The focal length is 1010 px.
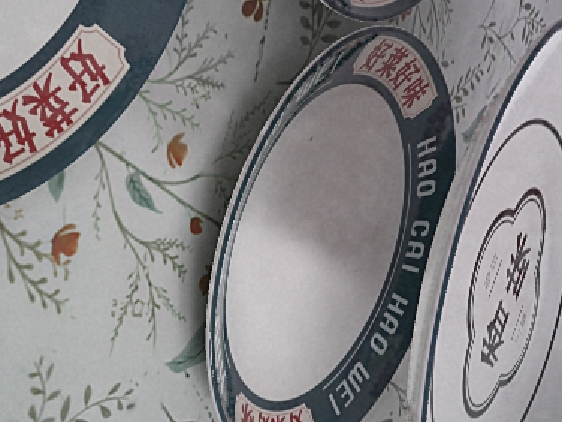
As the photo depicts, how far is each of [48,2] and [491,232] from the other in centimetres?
14.4

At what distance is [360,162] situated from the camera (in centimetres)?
42.0

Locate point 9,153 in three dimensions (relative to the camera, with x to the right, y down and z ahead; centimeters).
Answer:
(-6.8, -1.4, 24.9)

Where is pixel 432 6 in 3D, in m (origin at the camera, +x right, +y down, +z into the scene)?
(0.067, -0.090, 0.452)

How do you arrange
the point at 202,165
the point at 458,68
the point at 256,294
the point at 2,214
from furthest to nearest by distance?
the point at 458,68 → the point at 256,294 → the point at 202,165 → the point at 2,214

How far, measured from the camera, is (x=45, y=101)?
258 mm

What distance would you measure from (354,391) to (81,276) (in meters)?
0.185

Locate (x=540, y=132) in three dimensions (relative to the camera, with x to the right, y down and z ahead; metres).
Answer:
(0.082, -0.025, 0.327)

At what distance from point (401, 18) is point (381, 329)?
0.139m

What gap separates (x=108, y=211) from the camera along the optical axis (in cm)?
30.7

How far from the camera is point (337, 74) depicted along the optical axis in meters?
0.378

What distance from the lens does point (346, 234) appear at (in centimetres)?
42.5

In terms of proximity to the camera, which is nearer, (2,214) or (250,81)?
(2,214)

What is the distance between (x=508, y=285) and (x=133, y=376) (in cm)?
12.7

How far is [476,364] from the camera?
0.316 m

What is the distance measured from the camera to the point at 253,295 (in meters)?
0.377

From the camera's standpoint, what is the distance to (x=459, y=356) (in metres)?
0.301

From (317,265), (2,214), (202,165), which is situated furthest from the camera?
(317,265)

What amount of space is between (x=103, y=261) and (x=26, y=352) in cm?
3.8

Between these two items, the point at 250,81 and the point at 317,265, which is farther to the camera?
the point at 317,265

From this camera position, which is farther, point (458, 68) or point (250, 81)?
point (458, 68)

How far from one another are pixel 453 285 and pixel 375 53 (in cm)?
13.4

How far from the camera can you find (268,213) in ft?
1.218
